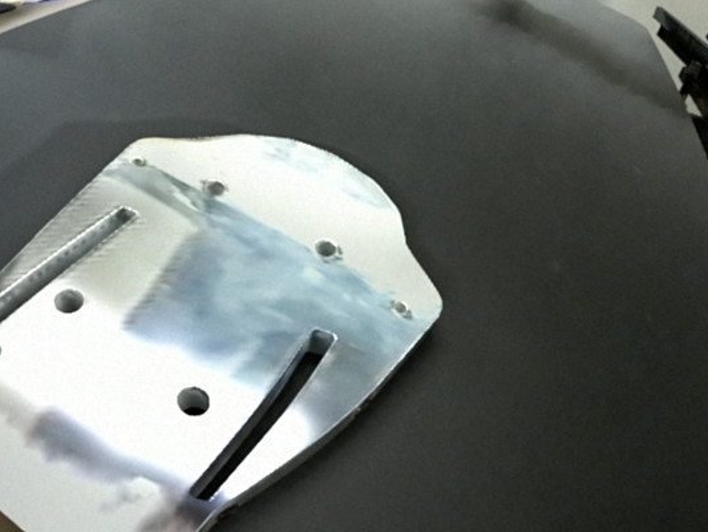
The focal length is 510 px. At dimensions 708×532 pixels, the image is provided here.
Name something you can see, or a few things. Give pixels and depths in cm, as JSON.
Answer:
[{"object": "silver metal plate", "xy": [81, 351], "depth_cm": 17.4}]

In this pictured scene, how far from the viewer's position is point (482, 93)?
1.482 ft

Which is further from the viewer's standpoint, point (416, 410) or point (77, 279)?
point (416, 410)

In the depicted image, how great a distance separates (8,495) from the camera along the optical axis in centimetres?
13.0

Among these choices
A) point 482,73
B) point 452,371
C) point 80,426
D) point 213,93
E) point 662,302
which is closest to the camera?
point 80,426

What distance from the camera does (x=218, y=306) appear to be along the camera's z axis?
0.206m

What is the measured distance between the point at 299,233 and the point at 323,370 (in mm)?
76

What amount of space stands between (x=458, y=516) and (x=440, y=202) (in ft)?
0.640

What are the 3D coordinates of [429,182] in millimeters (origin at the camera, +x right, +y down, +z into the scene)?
(51, -54, 333)

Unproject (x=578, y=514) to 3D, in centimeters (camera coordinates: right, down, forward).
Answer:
(10.2, 11.5, 19.7)

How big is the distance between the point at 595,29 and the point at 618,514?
0.854 meters

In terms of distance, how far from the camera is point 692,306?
0.312m

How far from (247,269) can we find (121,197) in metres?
0.076

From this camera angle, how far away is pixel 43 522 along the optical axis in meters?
0.129

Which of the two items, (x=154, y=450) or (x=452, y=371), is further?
(x=452, y=371)

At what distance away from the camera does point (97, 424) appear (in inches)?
6.23

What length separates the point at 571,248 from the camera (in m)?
0.323

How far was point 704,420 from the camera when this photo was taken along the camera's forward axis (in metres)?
0.245
